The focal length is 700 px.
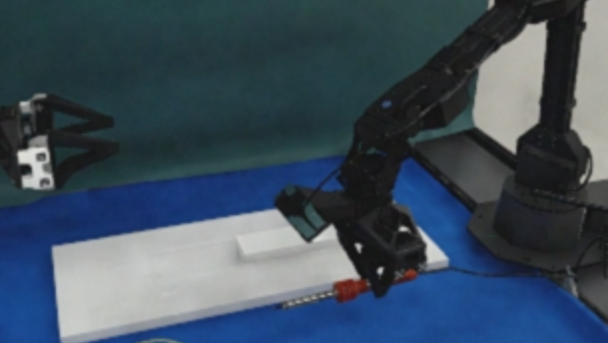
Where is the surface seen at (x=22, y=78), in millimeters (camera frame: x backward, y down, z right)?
(-1147, -154, -466)

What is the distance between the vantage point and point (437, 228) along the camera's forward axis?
118.0 cm

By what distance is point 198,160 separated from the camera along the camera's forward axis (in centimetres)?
131.9

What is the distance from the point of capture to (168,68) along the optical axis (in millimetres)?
1226

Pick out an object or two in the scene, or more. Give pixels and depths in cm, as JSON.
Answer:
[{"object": "red soldering iron", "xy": [345, 294], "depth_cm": 84.4}]

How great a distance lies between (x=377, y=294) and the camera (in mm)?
861

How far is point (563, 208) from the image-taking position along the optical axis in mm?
1049

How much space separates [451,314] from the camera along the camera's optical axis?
0.985 meters

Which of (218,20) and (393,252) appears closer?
(393,252)

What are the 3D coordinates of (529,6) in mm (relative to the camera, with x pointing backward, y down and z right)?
(-836, -191, 261)

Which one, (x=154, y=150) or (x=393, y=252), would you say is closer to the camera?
(x=393, y=252)

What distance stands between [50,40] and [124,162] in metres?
0.256

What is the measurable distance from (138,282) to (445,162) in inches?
26.54

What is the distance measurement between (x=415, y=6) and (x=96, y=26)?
0.588 metres

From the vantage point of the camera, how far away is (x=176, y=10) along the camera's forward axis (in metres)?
1.186

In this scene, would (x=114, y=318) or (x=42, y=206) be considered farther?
(x=42, y=206)

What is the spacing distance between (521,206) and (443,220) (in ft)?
0.541

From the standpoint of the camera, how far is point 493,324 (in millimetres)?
968
